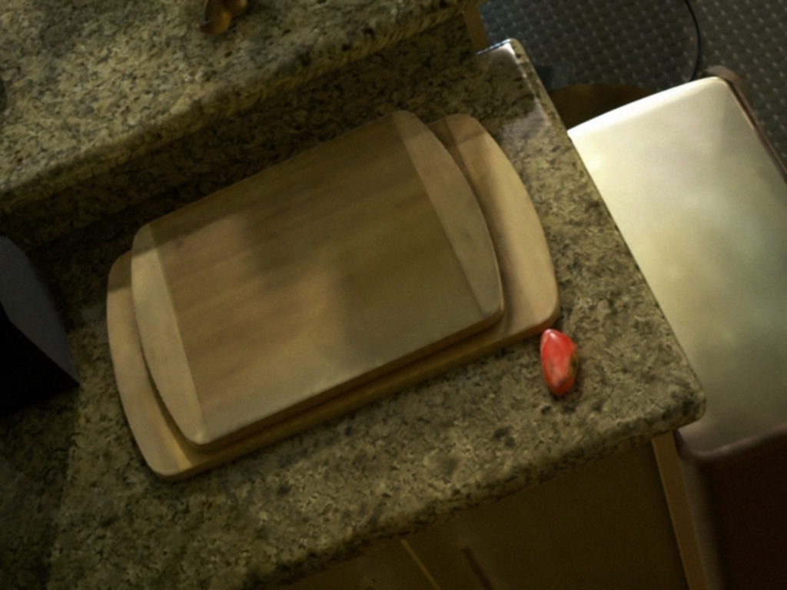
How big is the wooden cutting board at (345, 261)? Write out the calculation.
True size ≈ 36.5 cm
Endpoints: (143, 352), (477, 203)
Size in pixels = √((477 - 143)² + (352 - 203)²) = 366 px
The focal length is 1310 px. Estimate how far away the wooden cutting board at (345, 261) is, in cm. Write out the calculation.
Depth = focal length · true size / size in pixels = 1310 · 36.5 / 366 = 130.6 cm
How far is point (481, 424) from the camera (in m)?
1.207
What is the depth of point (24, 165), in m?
1.381
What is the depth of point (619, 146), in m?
1.567
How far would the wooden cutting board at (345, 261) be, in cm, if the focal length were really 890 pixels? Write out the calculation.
Depth = focal length · true size / size in pixels = 890 · 36.5 / 366 = 88.8 cm
